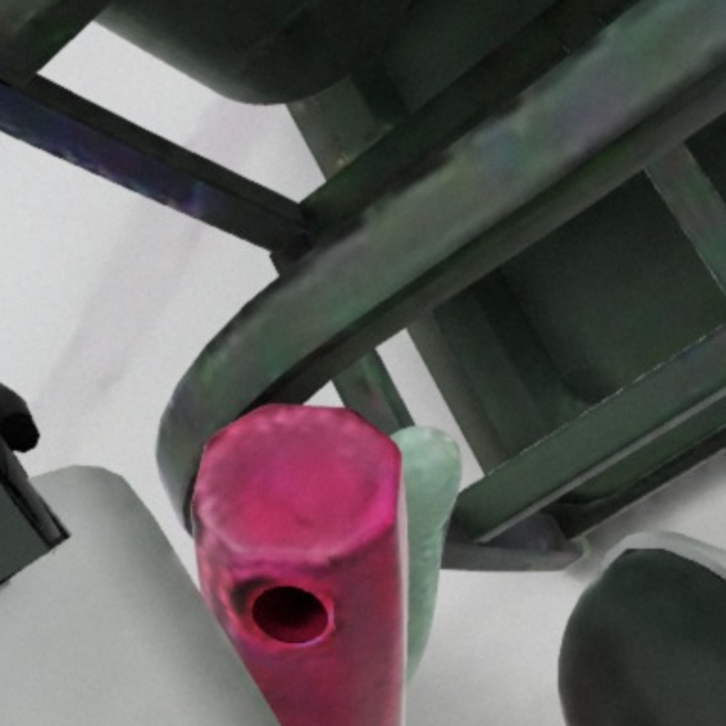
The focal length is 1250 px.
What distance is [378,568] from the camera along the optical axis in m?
0.129

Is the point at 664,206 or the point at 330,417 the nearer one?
the point at 330,417

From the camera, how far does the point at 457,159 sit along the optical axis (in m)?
0.133

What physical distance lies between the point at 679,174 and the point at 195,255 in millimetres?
195

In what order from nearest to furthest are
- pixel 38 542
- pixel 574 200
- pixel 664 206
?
pixel 38 542 < pixel 574 200 < pixel 664 206

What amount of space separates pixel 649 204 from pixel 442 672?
13.9cm

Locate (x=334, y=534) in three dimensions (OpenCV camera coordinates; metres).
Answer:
(-0.003, 0.017, 0.124)

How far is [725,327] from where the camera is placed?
240 millimetres

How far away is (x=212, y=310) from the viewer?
15.73 inches

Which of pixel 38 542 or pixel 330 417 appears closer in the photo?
pixel 38 542

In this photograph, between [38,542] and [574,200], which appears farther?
[574,200]

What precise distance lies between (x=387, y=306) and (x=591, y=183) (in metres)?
0.025

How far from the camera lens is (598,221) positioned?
1.090ft

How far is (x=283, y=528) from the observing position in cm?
12.5

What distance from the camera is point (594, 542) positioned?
0.332 m

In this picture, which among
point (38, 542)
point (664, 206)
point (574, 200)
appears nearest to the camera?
point (38, 542)

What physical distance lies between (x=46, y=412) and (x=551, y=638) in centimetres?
19.1

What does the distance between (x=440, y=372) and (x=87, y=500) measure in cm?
29.2

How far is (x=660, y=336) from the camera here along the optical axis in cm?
32.0

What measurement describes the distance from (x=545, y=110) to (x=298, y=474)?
4.5cm

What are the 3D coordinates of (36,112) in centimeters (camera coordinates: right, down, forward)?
(-5.5, -4.2, 21.2)

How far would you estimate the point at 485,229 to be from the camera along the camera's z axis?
131 millimetres

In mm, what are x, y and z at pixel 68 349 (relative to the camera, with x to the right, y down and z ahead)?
(-99, -4, 425)
